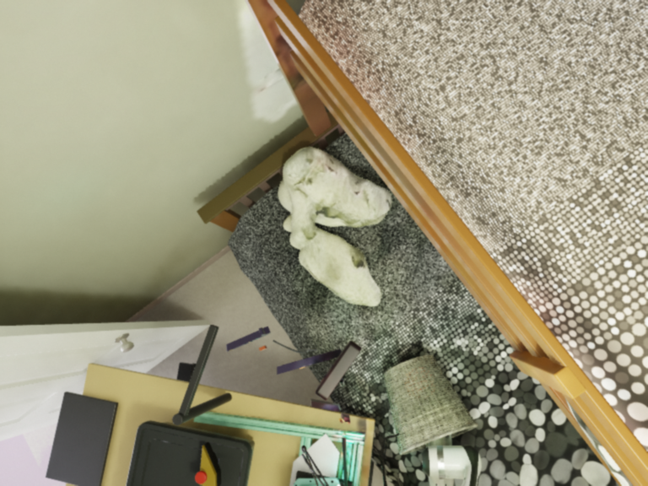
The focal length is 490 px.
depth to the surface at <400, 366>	1.69 m.
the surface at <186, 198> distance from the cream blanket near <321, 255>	0.62 m.
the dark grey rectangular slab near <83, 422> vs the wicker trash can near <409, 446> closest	The wicker trash can.
